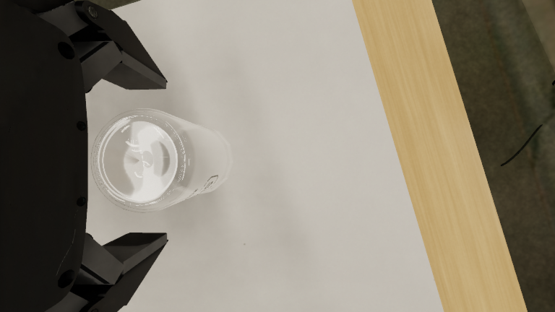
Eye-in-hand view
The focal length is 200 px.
From where the picture was taken, the clear cup at 144,147 is about 13.1 cm away.
distance from the spot at 248,170 to the clear cup at 144,147 is roughly 11.2 cm
The spot at 11,32 sits 4.8 cm from the camera.
